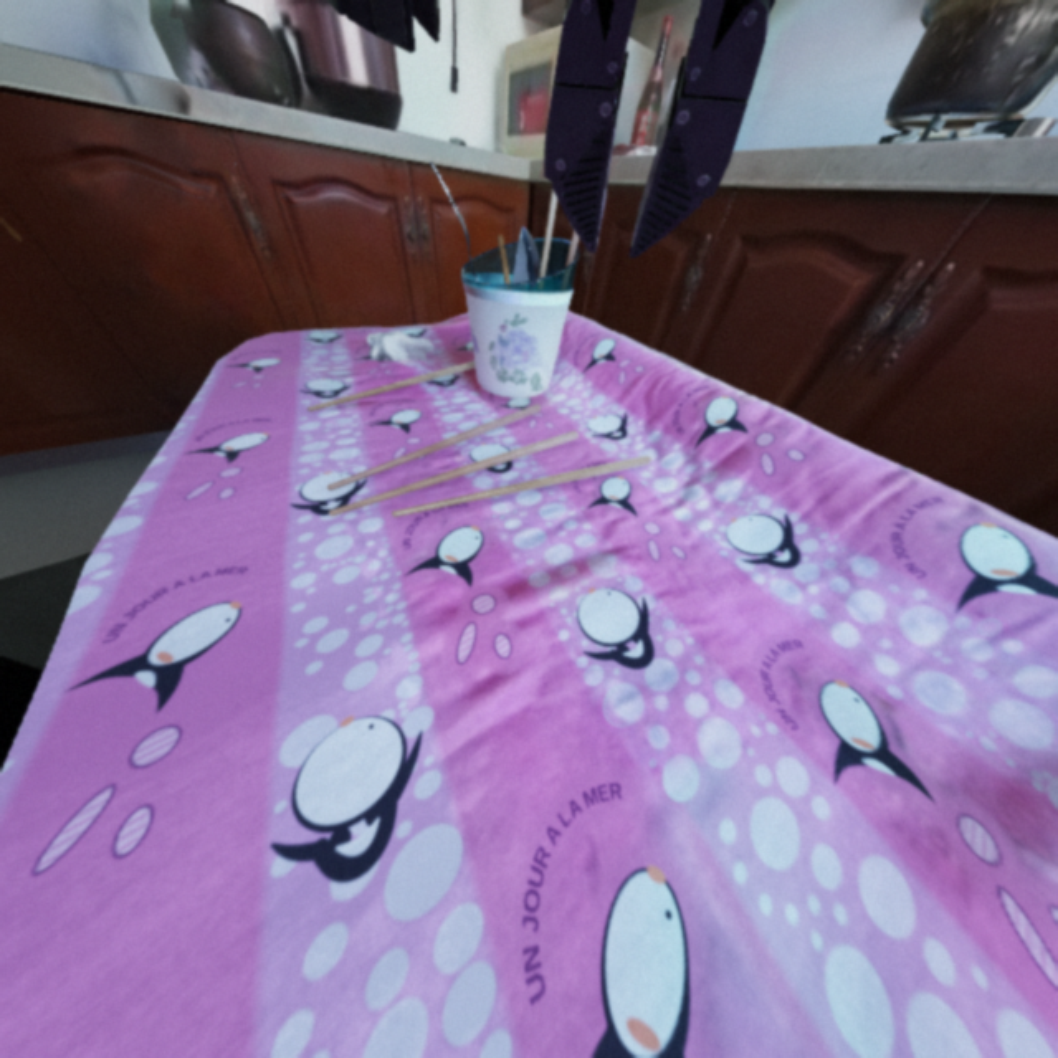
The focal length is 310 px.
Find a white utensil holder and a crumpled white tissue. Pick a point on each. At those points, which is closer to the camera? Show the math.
White utensil holder: at (509, 366), depth ≈ 35.3 cm
Crumpled white tissue: at (386, 341), depth ≈ 44.2 cm
Depths: 35.3 < 44.2
Closer: white utensil holder
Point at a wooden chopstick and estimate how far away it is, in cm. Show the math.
Location: (614, 468)
Edge pixels: (391, 515), (651, 458)
Size in the image = √((651 - 391)² + (515 - 458)²) = 266 px
True size ≈ 23.9 cm
Distance from the camera = focal length · true size / size in the image = 310 · 23.9 / 266 = 27.9 cm
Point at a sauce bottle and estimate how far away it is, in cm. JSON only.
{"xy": [650, 121], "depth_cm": 100.3}
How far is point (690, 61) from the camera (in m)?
0.101
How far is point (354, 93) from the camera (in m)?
0.876
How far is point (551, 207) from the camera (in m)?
0.332
